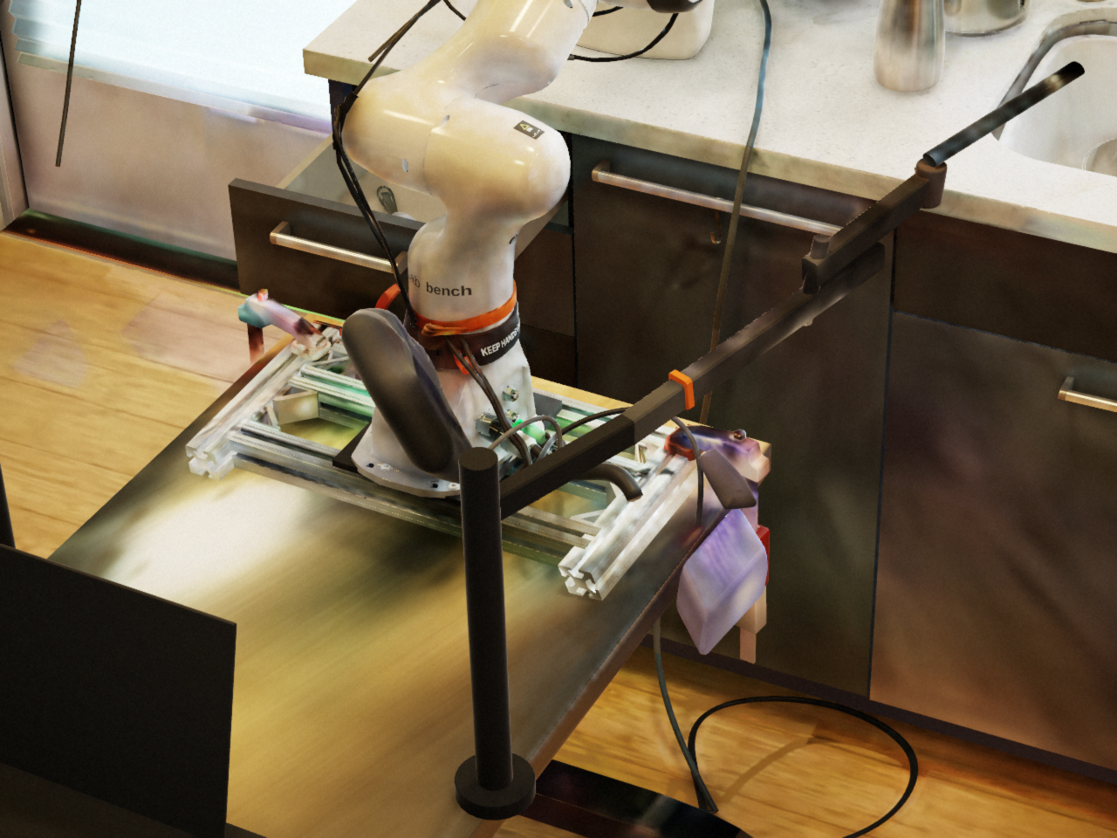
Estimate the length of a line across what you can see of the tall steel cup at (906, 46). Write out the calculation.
True size: about 8.5 cm
Edge pixels: (873, 46), (945, 46)
Apparent size = 945 - 873 = 72 px
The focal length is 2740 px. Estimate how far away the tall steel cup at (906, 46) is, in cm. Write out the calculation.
Depth = focal length * true size / apparent size = 2740 * 8.5 / 72 = 323.5 cm
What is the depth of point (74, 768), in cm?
241.4
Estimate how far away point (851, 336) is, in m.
3.31
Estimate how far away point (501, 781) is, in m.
2.54
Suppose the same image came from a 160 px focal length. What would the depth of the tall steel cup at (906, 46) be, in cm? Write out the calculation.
Depth = focal length * true size / apparent size = 160 * 8.5 / 72 = 18.9 cm
